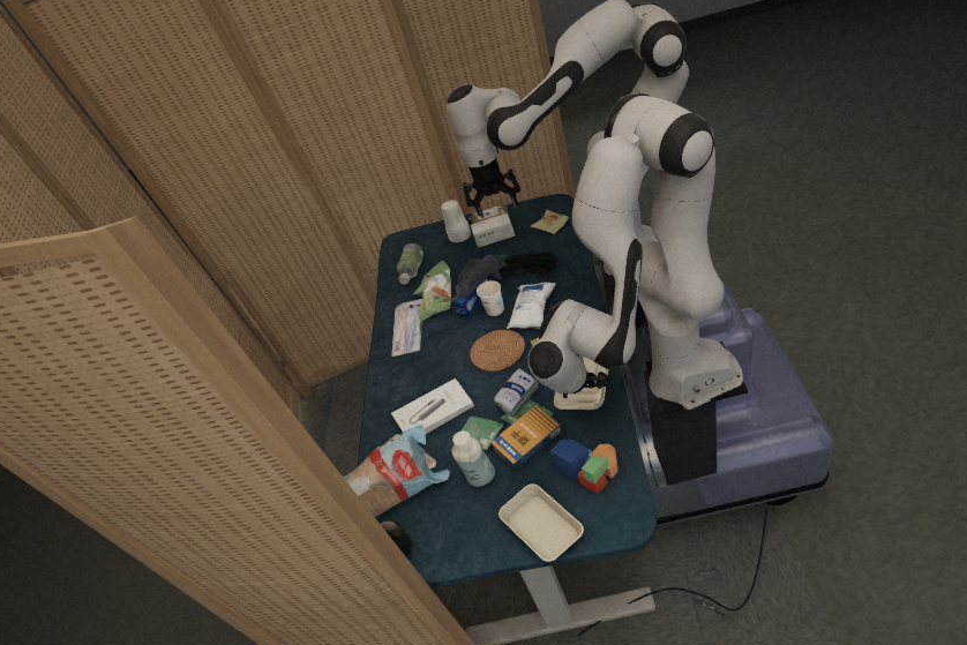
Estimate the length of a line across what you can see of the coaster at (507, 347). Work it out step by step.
True span ≈ 15.5 cm
Edges: (470, 359), (523, 341)
Span in pixels = √((523 - 470)² + (359 - 341)²) = 56 px
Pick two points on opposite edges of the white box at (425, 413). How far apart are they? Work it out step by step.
True span ≈ 19.1 cm
Edges: (400, 427), (465, 392)
Span in pixels = √((465 - 400)² + (427 - 392)²) = 74 px
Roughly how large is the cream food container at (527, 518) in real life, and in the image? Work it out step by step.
True span ≈ 17.0 cm
Edges: (514, 495), (567, 548)
Span in pixels = √((567 - 514)² + (548 - 495)²) = 75 px
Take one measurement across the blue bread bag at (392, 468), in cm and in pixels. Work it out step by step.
True span ≈ 13.8 cm
Edges: (380, 446), (409, 497)
Span in pixels = √((409 - 380)² + (497 - 446)²) = 59 px
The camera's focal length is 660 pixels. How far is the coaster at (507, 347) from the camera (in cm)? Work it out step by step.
Distance from the camera = focal length × true span / span in pixels = 660 × 15.5 / 56 = 182.7 cm
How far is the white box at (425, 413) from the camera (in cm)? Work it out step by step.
Distance from the camera = focal length × true span / span in pixels = 660 × 19.1 / 74 = 170.4 cm
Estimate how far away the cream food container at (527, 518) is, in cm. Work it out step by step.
Distance from the camera = focal length × true span / span in pixels = 660 × 17.0 / 75 = 149.6 cm
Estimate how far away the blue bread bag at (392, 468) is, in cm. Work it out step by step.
Distance from the camera = focal length × true span / span in pixels = 660 × 13.8 / 59 = 154.4 cm
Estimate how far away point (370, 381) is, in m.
1.869
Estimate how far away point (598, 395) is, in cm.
154.1
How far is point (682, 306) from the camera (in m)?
1.322
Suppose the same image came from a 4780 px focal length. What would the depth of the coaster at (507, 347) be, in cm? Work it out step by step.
Distance from the camera = focal length × true span / span in pixels = 4780 × 15.5 / 56 = 1323.0 cm
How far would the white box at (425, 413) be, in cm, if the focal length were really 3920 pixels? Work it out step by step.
Distance from the camera = focal length × true span / span in pixels = 3920 × 19.1 / 74 = 1011.8 cm
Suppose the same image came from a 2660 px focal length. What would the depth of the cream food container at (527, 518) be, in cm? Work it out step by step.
Distance from the camera = focal length × true span / span in pixels = 2660 × 17.0 / 75 = 602.9 cm
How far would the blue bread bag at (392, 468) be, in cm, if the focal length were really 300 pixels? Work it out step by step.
Distance from the camera = focal length × true span / span in pixels = 300 × 13.8 / 59 = 70.2 cm
